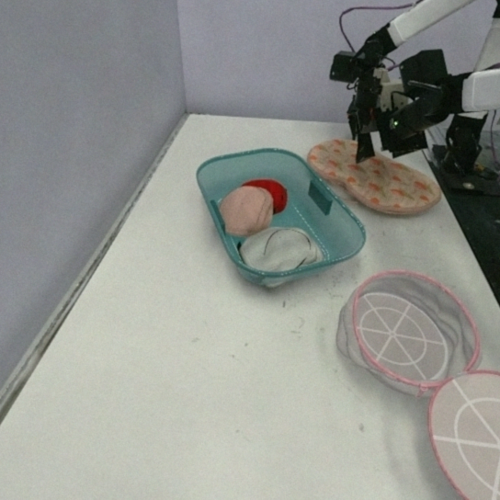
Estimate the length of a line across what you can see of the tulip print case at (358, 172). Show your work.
Actual span ≈ 31.4 cm
Edges: (310, 149), (431, 207)
Span in pixels = √((431 - 310)² + (207 - 149)²) = 134 px
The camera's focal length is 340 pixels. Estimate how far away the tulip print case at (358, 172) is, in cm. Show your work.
Distance from the camera = focal length × actual span / span in pixels = 340 × 31.4 / 134 = 79.7 cm
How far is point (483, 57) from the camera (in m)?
0.697
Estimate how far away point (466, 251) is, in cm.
66.3
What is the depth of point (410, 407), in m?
0.453
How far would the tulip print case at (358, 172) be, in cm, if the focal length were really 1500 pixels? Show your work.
Distance from the camera = focal length × actual span / span in pixels = 1500 × 31.4 / 134 = 351.5 cm
